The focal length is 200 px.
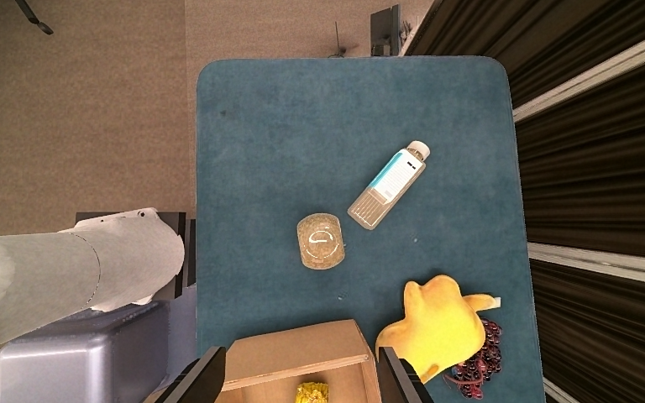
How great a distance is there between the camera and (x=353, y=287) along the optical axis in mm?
416

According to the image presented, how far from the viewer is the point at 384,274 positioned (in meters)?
0.419

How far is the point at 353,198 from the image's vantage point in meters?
0.430

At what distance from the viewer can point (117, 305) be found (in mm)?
319

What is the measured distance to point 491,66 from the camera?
1.504ft

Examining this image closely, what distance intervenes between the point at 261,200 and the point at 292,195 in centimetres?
6.7

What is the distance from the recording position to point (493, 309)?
1.368 ft

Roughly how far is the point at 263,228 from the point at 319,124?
0.257 m

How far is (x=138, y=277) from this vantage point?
318 millimetres

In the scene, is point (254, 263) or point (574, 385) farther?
point (574, 385)

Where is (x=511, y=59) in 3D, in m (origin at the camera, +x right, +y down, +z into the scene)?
(0.591, -0.444, 0.623)

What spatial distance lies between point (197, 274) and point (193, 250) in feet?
0.178

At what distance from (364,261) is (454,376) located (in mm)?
279

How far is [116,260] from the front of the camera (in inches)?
11.17

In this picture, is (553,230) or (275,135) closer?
(275,135)

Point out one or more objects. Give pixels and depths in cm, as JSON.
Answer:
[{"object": "yellow plush toy", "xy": [447, 339], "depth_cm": 32.3}, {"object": "clear bottle", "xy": [380, 186], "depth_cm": 37.7}]

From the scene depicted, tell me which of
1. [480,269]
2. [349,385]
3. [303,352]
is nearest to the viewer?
[303,352]

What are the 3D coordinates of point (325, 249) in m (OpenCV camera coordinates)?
(0.005, 0.078, 0.323)
